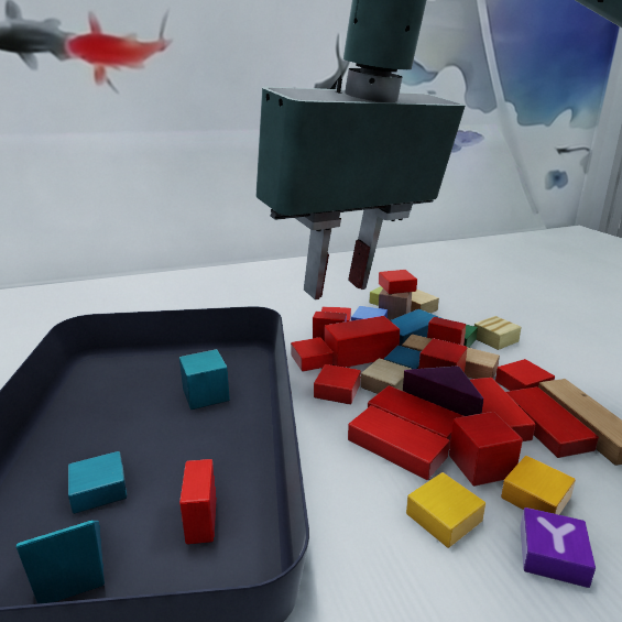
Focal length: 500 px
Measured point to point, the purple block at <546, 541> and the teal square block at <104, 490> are 9 inches apart.
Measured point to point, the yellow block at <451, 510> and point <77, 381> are 12 inches apart.
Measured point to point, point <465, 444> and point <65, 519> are 9 inches apart.
